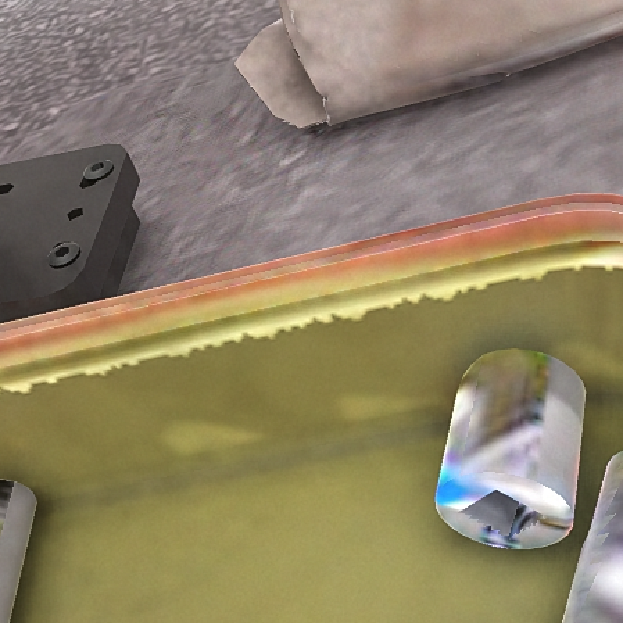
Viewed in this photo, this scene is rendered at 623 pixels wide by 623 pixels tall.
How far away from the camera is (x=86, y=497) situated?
0.746ft

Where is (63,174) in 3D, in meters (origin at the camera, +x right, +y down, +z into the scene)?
(-0.076, -0.042, 0.293)

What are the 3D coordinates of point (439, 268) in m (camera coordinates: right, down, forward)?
(0.025, -0.008, 0.184)

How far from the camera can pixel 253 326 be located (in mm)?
194

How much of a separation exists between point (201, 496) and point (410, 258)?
0.259 feet

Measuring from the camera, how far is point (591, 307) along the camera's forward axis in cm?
19.0

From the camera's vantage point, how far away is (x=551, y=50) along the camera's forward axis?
1.013ft

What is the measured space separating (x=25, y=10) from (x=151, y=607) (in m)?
0.372

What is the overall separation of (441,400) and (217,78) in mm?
210

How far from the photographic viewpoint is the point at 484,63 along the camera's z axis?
0.308 meters

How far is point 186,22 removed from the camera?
0.419 metres

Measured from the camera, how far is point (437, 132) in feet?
1.002

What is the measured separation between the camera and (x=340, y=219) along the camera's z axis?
0.287 m

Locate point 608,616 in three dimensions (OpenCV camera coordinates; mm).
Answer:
(48, 49, 147)

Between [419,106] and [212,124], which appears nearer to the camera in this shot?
[419,106]

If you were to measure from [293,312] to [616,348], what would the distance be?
69 mm

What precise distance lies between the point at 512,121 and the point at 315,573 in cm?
16.7

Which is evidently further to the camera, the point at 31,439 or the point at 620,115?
the point at 620,115

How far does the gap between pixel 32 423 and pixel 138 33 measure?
26.0 cm

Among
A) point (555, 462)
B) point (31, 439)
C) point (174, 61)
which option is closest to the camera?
point (555, 462)

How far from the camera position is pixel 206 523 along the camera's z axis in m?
0.212

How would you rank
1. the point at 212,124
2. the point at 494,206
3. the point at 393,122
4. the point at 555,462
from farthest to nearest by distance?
the point at 212,124
the point at 393,122
the point at 494,206
the point at 555,462
